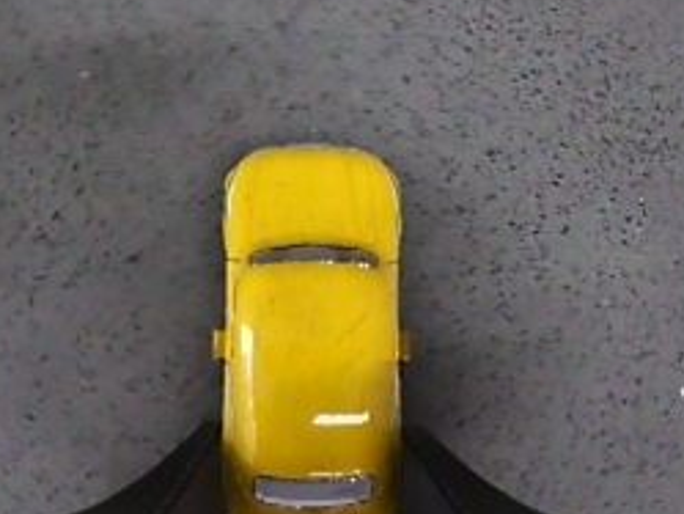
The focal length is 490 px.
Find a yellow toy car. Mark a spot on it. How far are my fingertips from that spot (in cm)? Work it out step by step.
Where the fingertips would meet: pixel (310, 452), depth ≈ 12.2 cm
Yellow toy car: pixel (314, 413), depth ≈ 9.3 cm
Ahead = object depth − fingertip depth = 9.3 − 12.2 = -2.9 cm
Right of the fingertips ≈ 0.1 cm
Down from the fingertips ≈ -2.0 cm
Distance = √(ahead² + right² + down²) = √((-2.9)² + 0.1² + (-2.0)²) = 3.5 cm
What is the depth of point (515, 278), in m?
0.14
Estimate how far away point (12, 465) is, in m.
0.12
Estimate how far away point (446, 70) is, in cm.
15.6
